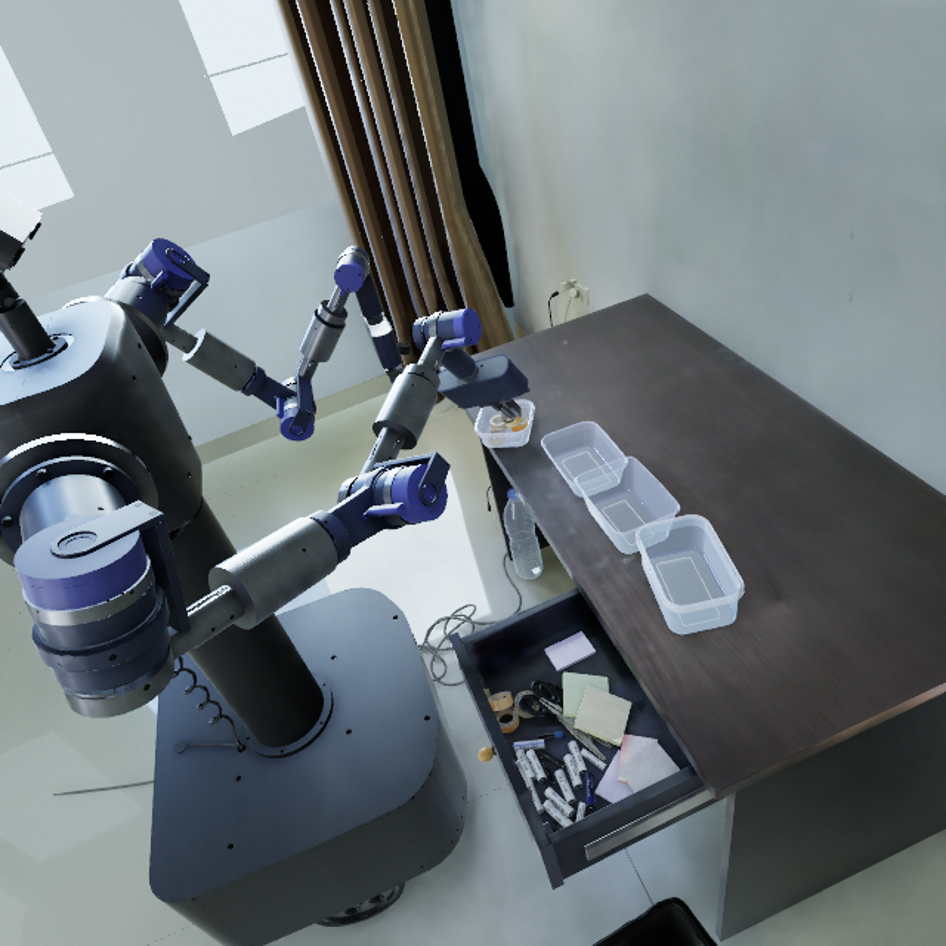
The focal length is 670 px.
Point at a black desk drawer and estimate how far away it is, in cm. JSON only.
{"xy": [519, 646], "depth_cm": 120.0}
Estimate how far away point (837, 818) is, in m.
1.106
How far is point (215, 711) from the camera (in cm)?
145.8
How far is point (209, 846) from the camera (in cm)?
123.3
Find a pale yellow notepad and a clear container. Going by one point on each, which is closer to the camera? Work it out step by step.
Pale yellow notepad: pixel (603, 719), depth ≈ 107.7 cm
Clear container: pixel (646, 503), depth ≈ 121.1 cm
Compare the depths: 107.7 < 121.1
Closer to the camera: pale yellow notepad
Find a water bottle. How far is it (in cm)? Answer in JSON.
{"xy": [531, 568], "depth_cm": 204.8}
